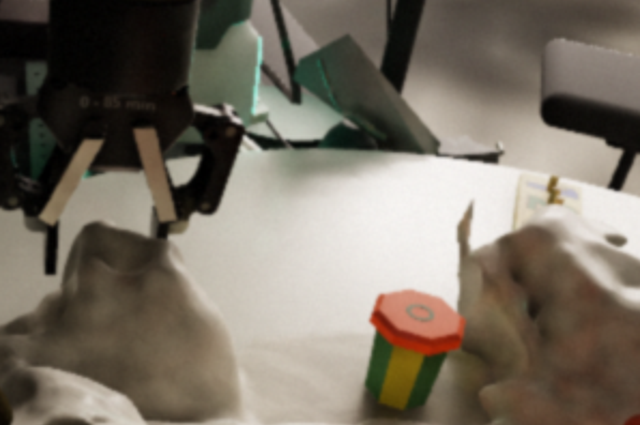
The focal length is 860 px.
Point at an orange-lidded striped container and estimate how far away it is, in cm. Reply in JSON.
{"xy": [406, 374], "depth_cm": 47.2}
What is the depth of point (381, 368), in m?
0.480
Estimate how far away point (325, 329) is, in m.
0.547
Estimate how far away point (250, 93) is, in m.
0.833
